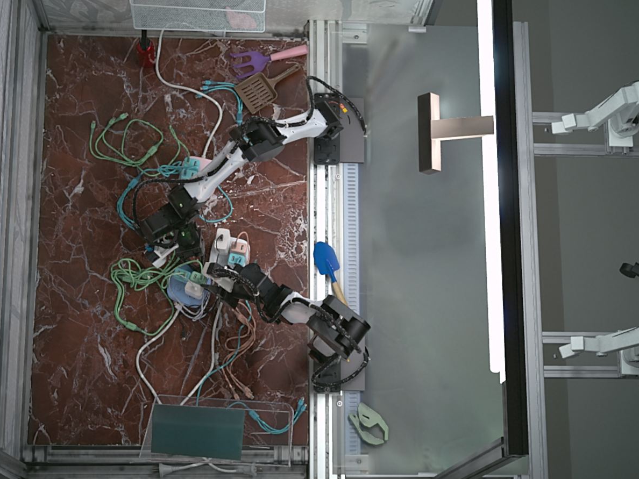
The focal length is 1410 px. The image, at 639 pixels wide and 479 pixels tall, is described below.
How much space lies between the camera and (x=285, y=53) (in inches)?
149.95

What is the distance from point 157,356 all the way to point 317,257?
0.488m

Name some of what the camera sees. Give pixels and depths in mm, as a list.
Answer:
- peach charging cable [249, 395]: 3585 mm
- dark teal rectangular panel [171, 425]: 3213 mm
- green charging cable [134, 327]: 3605 mm
- red spray bottle [146, 56]: 3703 mm

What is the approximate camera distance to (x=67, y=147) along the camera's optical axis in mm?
3719

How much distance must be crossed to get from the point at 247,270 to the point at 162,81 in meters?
0.664

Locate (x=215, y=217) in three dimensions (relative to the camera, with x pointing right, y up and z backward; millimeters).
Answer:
(-272, 57, -3701)

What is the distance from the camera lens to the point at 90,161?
3.714 m

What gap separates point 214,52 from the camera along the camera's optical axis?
3816 mm

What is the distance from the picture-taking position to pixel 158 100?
3.771m

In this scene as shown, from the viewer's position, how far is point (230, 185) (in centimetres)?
372.6

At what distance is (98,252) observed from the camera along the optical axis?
143.92 inches

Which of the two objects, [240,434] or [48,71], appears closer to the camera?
[240,434]

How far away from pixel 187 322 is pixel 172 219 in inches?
11.90

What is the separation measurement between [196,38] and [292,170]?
1.479ft

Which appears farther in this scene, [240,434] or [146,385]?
[146,385]

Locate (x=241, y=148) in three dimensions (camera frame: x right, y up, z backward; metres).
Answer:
(-0.188, 0.218, -3.381)

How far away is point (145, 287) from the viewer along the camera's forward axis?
11.948 feet
